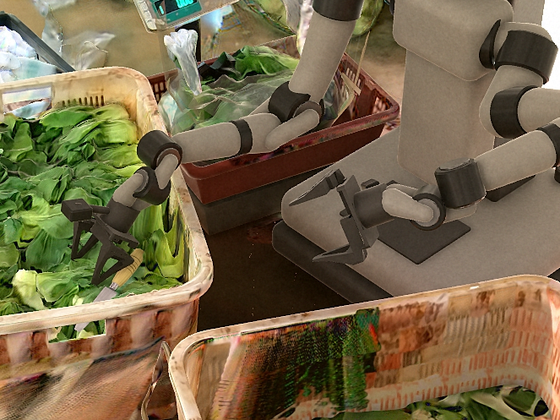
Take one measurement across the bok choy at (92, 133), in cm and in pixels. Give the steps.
Actual size ≈ 13.5 cm
Opposite edges: (67, 135), (137, 132)
Size in the image = sqrt((137 - 67)^2 + (135 - 132)^2) = 70 px
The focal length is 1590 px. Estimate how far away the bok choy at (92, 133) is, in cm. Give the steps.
Depth = focal length * actual size / size in the image = 1590 * 13.5 / 70 = 306.6 cm
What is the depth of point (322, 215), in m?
2.99
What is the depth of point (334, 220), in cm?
297.2
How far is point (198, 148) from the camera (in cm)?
276.1
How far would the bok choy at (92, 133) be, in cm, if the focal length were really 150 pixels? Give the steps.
Depth = focal length * actual size / size in the image = 150 * 13.5 / 70 = 28.9 cm
